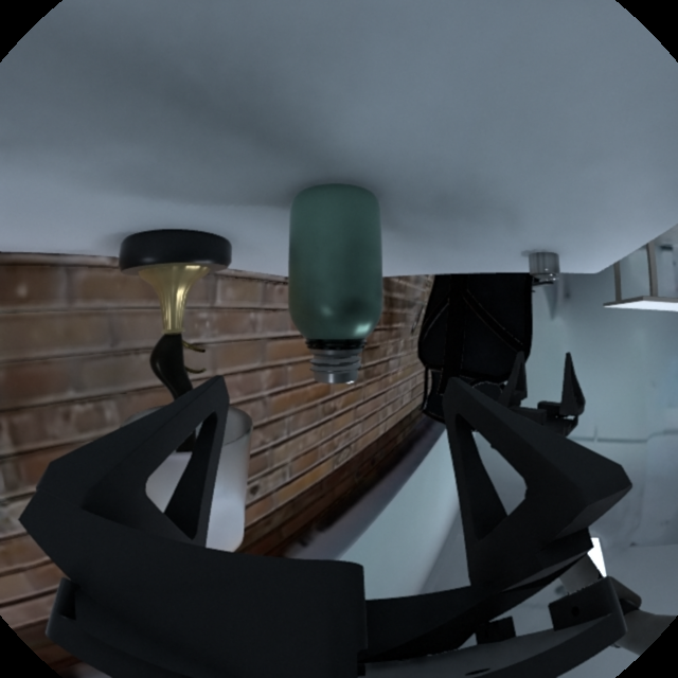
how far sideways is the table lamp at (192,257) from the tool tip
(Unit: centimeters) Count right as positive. -13.9
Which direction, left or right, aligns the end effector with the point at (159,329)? left
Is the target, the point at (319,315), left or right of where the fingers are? left
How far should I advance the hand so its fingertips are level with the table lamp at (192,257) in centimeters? 17.5
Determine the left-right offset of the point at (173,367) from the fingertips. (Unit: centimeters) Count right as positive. -18.8
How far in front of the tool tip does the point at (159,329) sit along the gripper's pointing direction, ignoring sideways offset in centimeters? 26.0
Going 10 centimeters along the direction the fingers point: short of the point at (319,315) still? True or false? False
